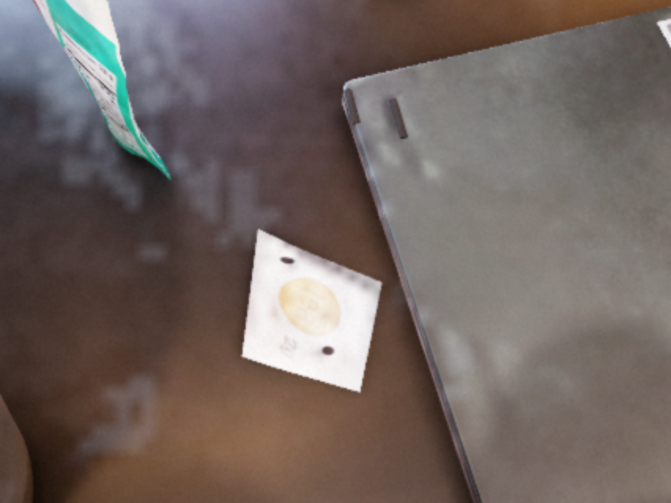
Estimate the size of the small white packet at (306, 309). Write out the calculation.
Real size ≈ 8.7 cm
Edges: (250, 293), (373, 328)
Size in the image = √((373 - 250)² + (328 - 293)²) = 128 px
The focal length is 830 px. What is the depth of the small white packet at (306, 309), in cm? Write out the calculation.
Depth = focal length × real size / size in the image = 830 × 8.7 / 128 = 56.4 cm
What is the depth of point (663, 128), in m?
0.63
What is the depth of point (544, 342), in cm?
55.2
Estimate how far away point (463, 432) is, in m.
0.52
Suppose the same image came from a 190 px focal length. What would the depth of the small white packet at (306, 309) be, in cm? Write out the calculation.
Depth = focal length × real size / size in the image = 190 × 8.7 / 128 = 12.9 cm
